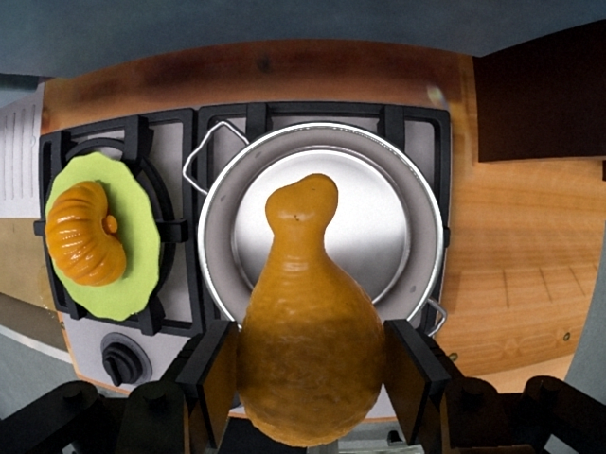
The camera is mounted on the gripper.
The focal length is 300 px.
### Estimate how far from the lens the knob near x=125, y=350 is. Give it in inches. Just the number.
7.5

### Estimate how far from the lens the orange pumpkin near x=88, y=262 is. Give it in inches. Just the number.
5.1

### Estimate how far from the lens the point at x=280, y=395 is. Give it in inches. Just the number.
2.6

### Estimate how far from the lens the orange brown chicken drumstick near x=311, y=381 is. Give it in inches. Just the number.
2.6

